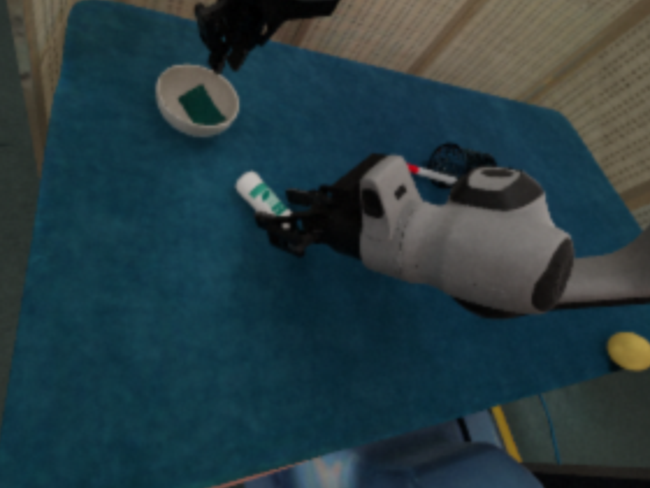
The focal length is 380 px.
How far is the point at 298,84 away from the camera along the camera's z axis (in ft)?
2.345

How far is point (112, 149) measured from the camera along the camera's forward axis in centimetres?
47.7

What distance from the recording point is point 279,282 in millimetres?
529

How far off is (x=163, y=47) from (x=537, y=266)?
2.037 feet

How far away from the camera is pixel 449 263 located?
369 millimetres

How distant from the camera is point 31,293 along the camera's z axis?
37.8 cm

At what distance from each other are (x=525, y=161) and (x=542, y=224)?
0.748 m

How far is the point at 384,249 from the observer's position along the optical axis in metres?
0.405

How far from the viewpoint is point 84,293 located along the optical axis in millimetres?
403

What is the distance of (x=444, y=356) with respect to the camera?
0.621 meters

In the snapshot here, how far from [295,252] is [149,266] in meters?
0.177

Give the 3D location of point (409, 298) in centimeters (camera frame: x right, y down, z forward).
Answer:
(12.4, 7.5, 63.3)

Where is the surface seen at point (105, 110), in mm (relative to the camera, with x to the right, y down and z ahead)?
(-315, -193, 492)

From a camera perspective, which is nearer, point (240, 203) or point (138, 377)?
point (138, 377)

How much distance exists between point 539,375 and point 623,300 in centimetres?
28.9

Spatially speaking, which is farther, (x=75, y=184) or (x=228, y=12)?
(x=75, y=184)

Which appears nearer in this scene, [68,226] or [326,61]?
[68,226]
